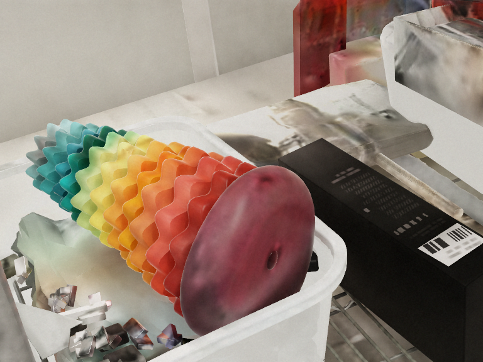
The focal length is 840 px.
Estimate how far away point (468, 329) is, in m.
0.758
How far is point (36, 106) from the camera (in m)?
1.516
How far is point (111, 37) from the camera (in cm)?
152.6
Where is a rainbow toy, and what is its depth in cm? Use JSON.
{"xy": [178, 234], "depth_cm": 69.4}
